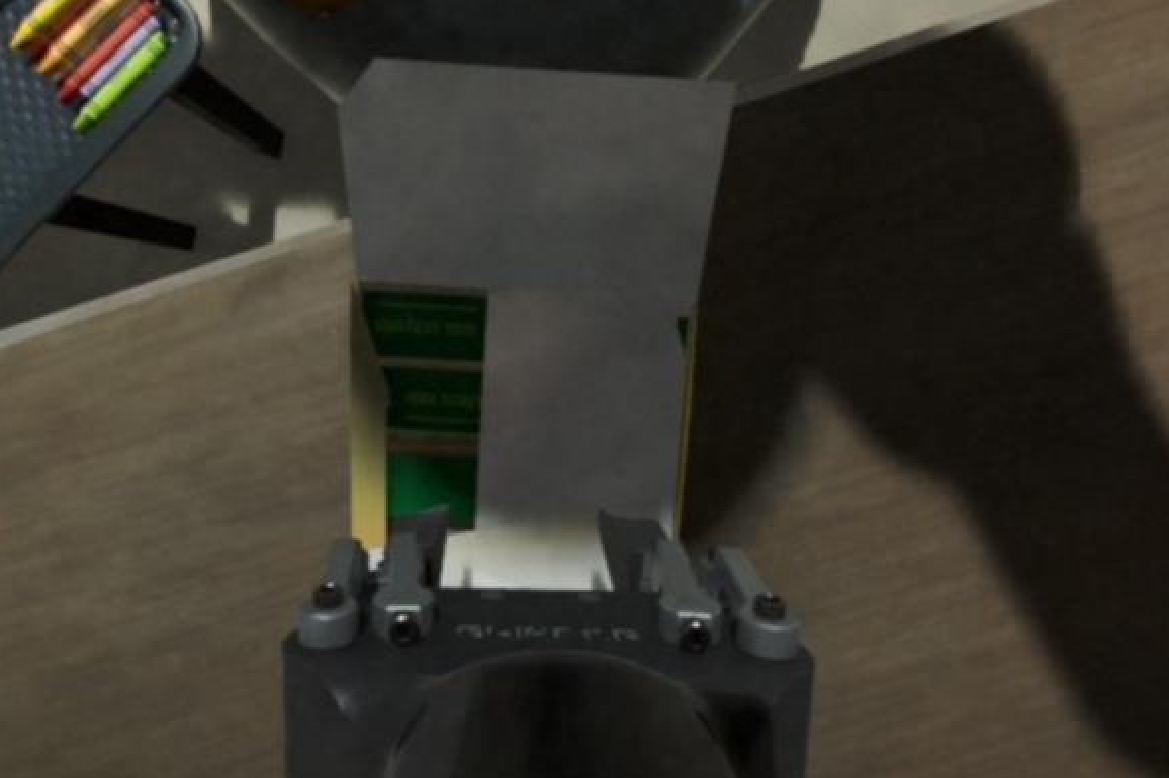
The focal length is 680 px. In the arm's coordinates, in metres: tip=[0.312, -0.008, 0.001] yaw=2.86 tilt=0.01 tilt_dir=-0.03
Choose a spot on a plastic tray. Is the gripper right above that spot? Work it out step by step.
Plastic tray: at (37, 209)
Going straight down, the gripper lands at: (520, 476)
Gap right in the image ~ -0.310 m
Gap up in the image ~ 0.128 m
Image right, in the arm's axes = (cos(yaw), sin(yaw)) = (cos(2.86), sin(2.86)) = (-0.961, 0.278)
Image up, in the arm's axes = (-sin(yaw), cos(yaw)) = (-0.278, -0.961)
Move = gap right * image right + gap up * image up = -0.310 * (-0.961, 0.278) + 0.128 * (-0.278, -0.961) = (0.262, -0.209) m
New position = tip + move = (0.312, -0.008) + (0.262, -0.209) = (0.574, -0.217) m
Length of the move = sqrt(0.262**2 + (-0.209)**2) = 0.335 m
Lined up (within 0.02 m)? 0.335 >= 0.02, so no
